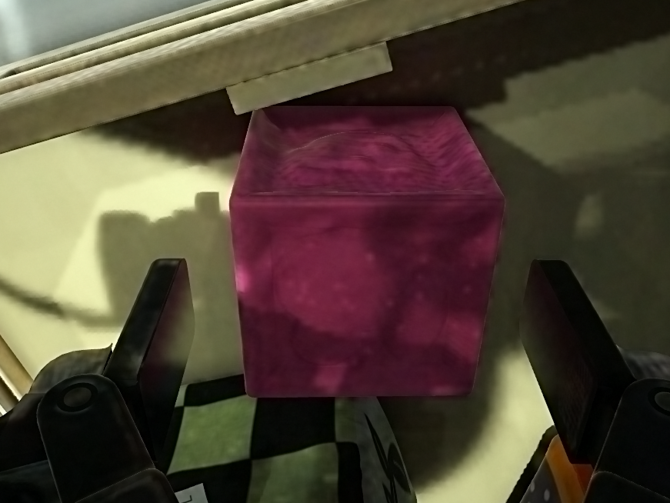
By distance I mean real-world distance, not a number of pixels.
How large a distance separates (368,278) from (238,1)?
70 millimetres

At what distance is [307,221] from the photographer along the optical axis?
4.78 inches

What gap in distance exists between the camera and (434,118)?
0.519 ft

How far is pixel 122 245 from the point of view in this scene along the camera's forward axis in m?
0.184

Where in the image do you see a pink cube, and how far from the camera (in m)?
(374, 210), 0.118 m

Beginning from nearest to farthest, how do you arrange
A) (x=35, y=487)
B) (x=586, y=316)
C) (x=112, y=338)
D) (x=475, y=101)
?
1. (x=35, y=487)
2. (x=586, y=316)
3. (x=475, y=101)
4. (x=112, y=338)

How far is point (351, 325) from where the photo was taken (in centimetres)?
13.6

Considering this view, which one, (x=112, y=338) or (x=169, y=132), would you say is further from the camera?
(x=112, y=338)

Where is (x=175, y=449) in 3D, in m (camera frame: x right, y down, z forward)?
(-0.048, 0.059, 0.185)

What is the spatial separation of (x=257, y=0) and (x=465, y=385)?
9.8 cm

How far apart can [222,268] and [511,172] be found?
0.298 ft

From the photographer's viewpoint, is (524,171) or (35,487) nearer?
(35,487)

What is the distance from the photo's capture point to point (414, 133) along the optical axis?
0.154 metres

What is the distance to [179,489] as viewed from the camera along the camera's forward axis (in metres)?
0.171

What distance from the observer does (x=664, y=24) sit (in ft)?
0.497

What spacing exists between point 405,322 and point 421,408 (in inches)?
3.85

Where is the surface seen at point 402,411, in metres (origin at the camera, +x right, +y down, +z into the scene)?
(0.024, 0.058, 0.224)

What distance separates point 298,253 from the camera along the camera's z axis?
0.416ft
